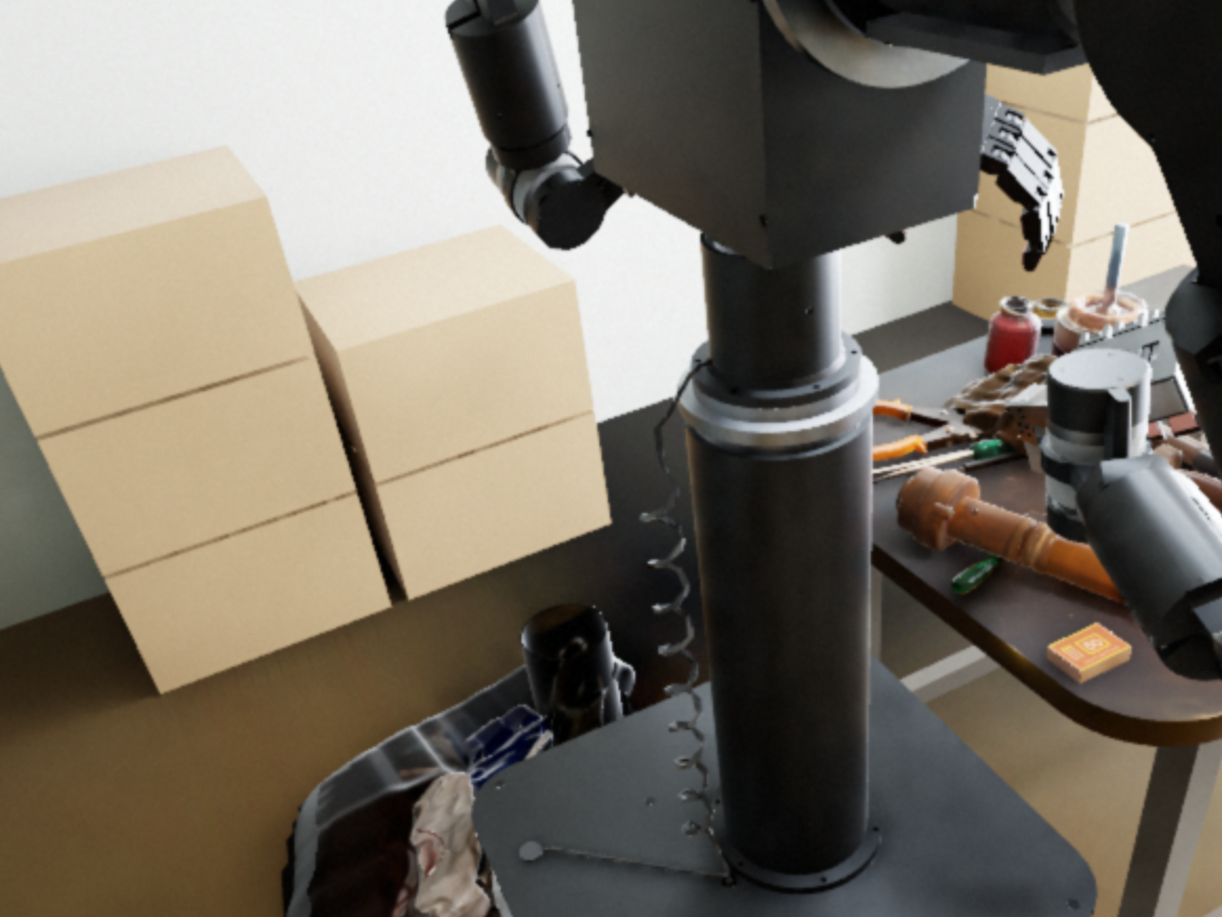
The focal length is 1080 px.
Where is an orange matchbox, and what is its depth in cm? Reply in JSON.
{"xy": [1073, 653], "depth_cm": 96.4}
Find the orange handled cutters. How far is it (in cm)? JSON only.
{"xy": [947, 423], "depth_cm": 131.2}
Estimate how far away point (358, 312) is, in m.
2.200
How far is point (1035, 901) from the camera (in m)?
1.173
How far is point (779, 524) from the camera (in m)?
0.951
